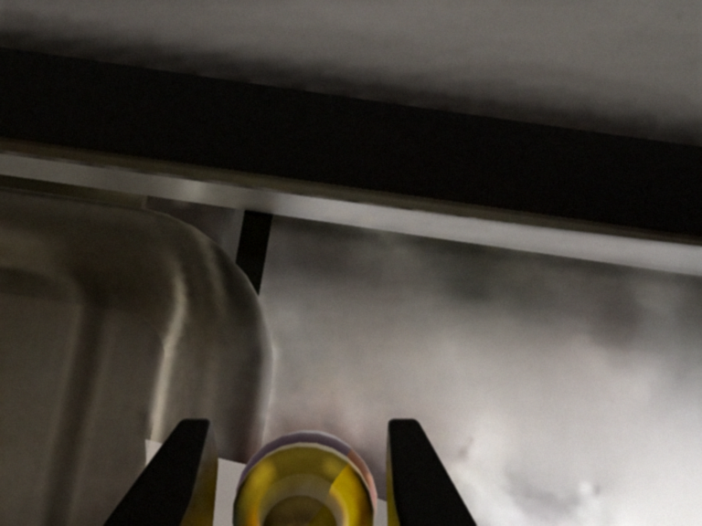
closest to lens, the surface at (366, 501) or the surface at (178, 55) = The surface at (366, 501).
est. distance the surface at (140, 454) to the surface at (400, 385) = 57 millimetres.
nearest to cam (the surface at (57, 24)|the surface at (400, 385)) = The surface at (57, 24).
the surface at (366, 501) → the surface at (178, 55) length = 81 millimetres.
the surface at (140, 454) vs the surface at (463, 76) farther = The surface at (140, 454).
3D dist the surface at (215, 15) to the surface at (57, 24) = 35 millimetres.
